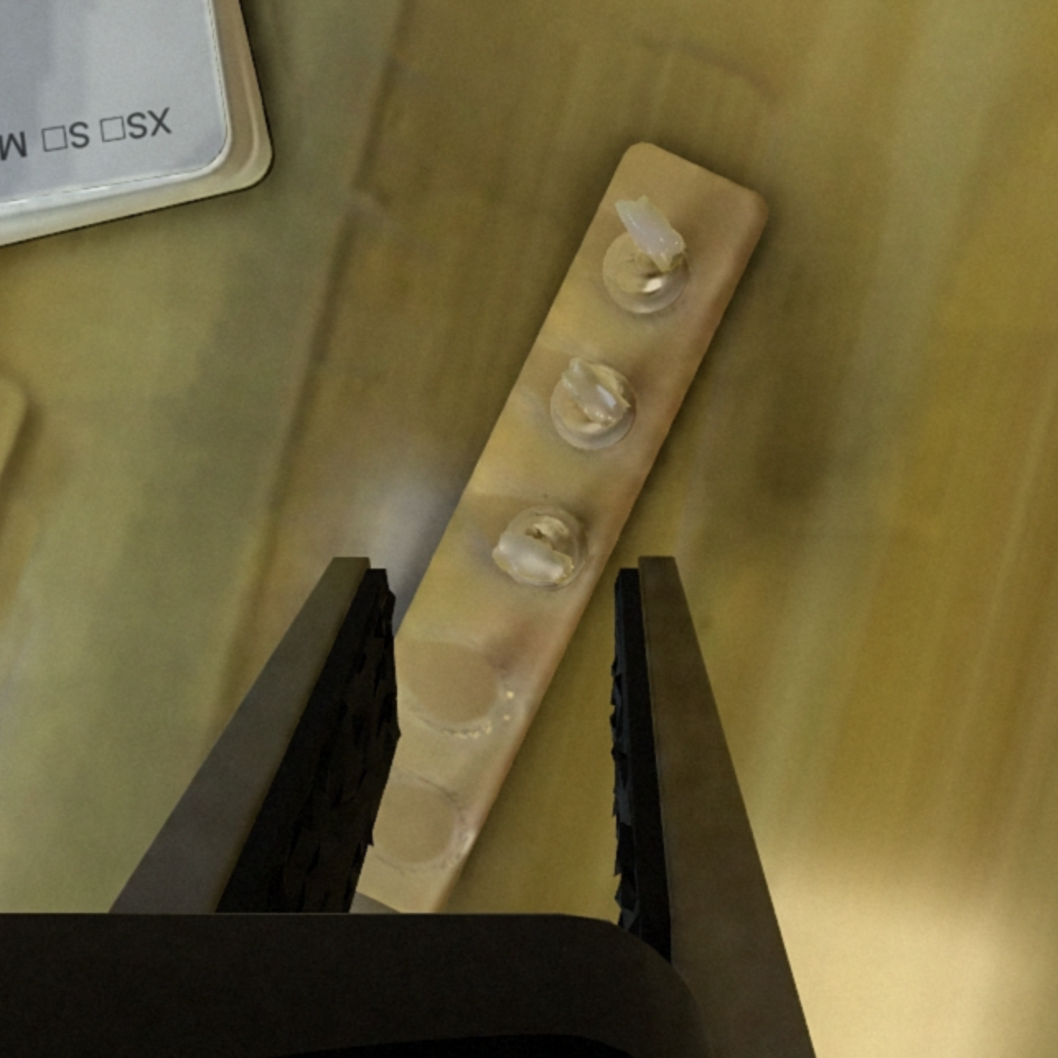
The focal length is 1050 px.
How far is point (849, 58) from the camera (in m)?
0.158
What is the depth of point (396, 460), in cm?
15.7
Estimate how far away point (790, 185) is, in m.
0.157
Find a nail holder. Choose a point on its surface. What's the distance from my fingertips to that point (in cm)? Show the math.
Where the fingertips would meet: at (506, 653), depth ≈ 11.9 cm
Nail holder: at (544, 538), depth ≈ 13.8 cm
Ahead = object depth - fingertip depth = 13.8 - 11.9 = 1.9 cm
Right of the fingertips ≈ 0.3 cm
Down from the fingertips ≈ -1.1 cm
Straight-line distance = √(ahead² + right² + down²) = √(1.9² + 0.3² + (-1.1)²) = 2.2 cm
